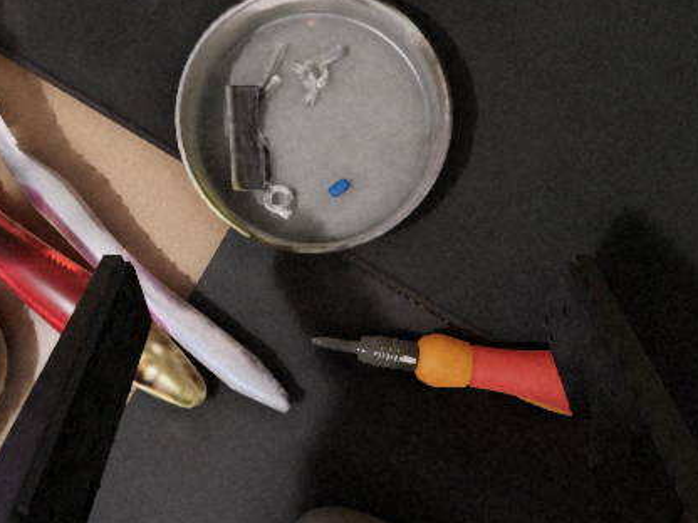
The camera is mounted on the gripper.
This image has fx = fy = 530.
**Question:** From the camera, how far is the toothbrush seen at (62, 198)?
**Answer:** 16.9 cm

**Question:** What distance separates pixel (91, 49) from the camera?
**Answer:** 18.2 cm

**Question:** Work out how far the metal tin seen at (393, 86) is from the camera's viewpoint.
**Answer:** 18.3 cm

